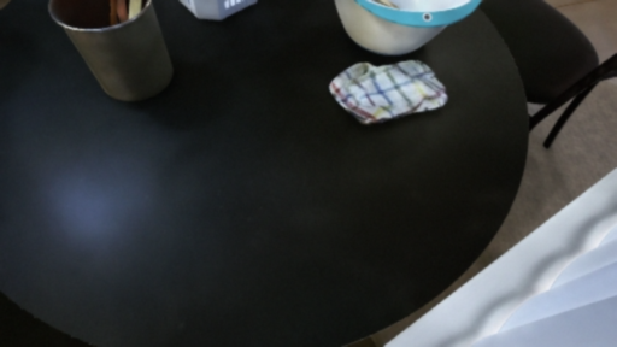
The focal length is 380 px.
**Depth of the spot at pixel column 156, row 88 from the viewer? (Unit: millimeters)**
670mm

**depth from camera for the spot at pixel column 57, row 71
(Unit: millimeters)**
701mm

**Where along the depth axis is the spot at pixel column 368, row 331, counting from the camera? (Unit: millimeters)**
495mm

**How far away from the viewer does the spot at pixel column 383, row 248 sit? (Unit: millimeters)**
554mm

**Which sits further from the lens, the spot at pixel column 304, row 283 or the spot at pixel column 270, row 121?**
the spot at pixel column 270, row 121

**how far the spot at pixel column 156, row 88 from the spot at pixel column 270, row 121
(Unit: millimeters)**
211mm

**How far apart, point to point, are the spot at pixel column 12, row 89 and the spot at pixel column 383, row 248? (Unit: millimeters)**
697mm

